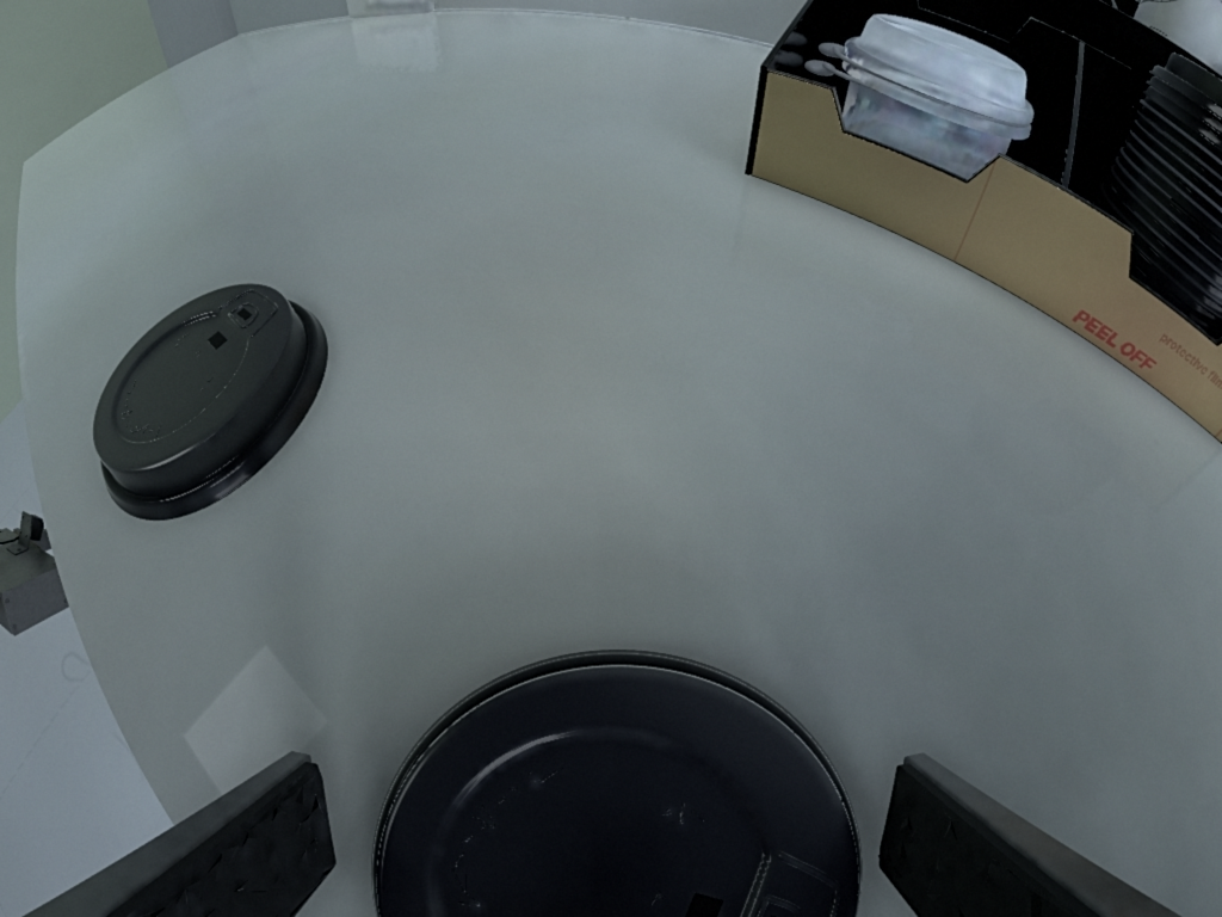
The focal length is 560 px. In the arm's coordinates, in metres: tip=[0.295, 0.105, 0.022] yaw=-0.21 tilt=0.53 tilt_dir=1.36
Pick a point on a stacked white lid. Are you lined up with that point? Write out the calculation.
Stacked white lid: pixel (917, 63)
Going straight down, the gripper lands at: (606, 842)
Gap right in the image: about 0.120 m
Gap up in the image: about 0.221 m
Image right, in the arm's axes = (cos(yaw), sin(yaw)) = (cos(-0.21), sin(-0.21)) = (0.978, -0.208)
Image up, in the arm's axes = (-sin(yaw), cos(yaw)) = (0.208, 0.978)
Move = gap right * image right + gap up * image up = 0.120 * (0.978, -0.208) + 0.221 * (0.208, 0.978) = (0.163, 0.191) m
Target = tip + move = (0.295, 0.105) + (0.163, 0.191) = (0.458, 0.296) m
Length of the move = sqrt(0.163^2 + 0.191^2) = 0.251 m
Lined up (within 0.02 m)? 0.251 >= 0.02, so no
